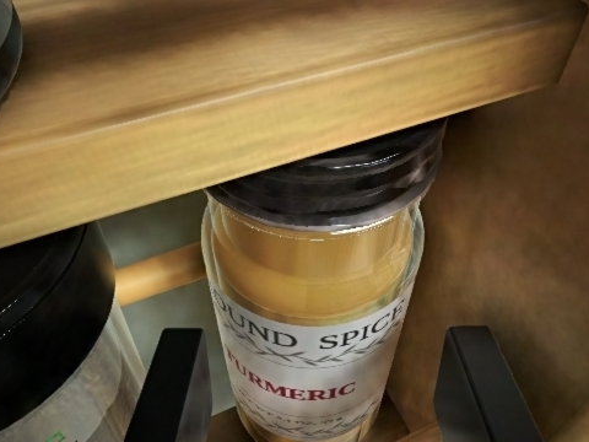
Operator: Verify: the spot at pixel column 41, row 343 has smaller depth from the camera than the spot at pixel column 201, row 300. (yes/no)
Robot: Yes.
Operator: From where this photo was taken, how far away is the spot at pixel column 504, row 274?
Robot: 89 mm.
Operator: Is the spot at pixel column 341, row 222 farther from the camera than the spot at pixel column 280, row 432, or is it the other way around?
Robot: The spot at pixel column 280, row 432.
Operator: What's the camera depth reading for the spot at pixel column 384, row 176?
Robot: 71 mm.
Operator: Let me know the depth of the spot at pixel column 574, row 39.
Robot: 62 mm.
Operator: What's the 3D distance the spot at pixel column 201, row 300 to the spot at pixel column 504, row 274?
Robot: 114 mm.
